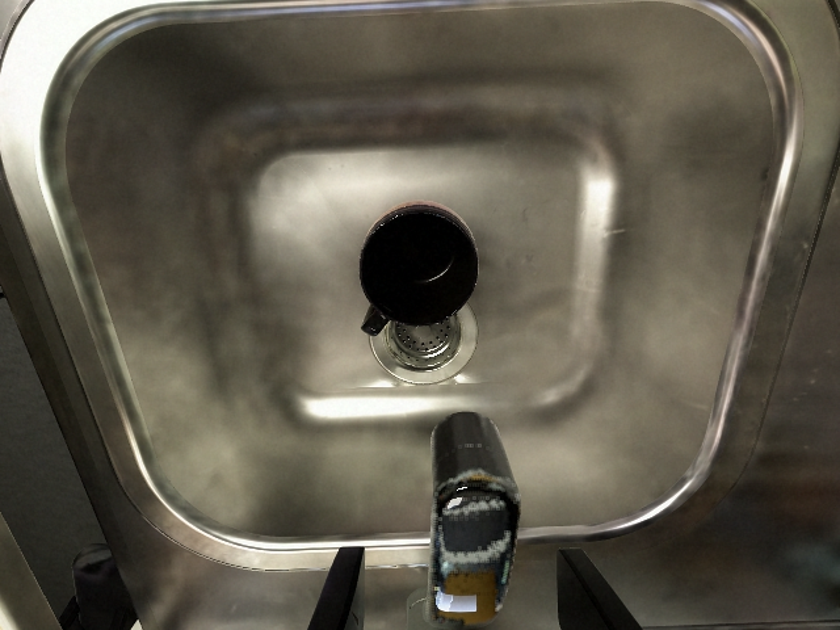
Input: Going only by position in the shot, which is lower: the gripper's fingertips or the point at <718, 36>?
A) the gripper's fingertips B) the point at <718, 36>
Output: A
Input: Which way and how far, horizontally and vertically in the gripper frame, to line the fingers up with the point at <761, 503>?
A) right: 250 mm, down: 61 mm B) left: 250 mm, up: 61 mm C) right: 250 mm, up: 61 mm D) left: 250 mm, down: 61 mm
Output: A
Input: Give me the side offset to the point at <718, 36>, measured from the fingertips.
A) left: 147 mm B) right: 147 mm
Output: B
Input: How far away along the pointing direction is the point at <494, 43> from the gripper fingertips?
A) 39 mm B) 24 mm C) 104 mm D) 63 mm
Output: C
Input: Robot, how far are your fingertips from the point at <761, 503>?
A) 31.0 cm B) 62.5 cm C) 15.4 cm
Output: A
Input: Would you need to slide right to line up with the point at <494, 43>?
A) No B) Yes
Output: B
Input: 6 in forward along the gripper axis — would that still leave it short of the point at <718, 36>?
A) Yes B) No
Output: B
